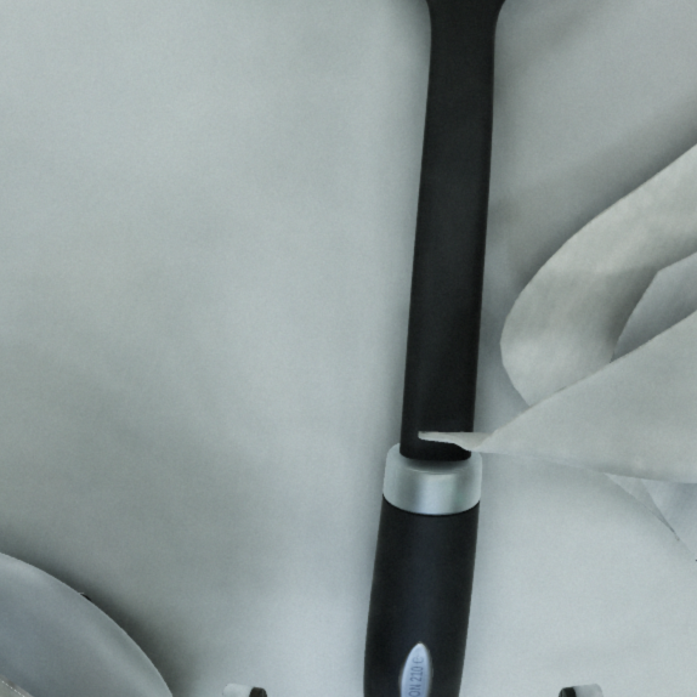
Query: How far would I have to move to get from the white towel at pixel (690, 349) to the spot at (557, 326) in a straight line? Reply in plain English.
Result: Around 0.040 m, point to point.
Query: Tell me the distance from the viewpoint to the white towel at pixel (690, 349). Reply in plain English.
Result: It's 0.089 m away.
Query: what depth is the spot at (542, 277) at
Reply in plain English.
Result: It's about 0.124 m away.
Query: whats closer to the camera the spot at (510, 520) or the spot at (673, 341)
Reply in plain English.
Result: the spot at (673, 341)
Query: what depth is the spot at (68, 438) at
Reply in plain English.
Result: Somewhere near 0.168 m.
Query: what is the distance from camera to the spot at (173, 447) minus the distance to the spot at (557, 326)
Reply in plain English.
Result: My estimate is 0.038 m.
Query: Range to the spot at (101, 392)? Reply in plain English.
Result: Roughly 0.162 m from the viewpoint.
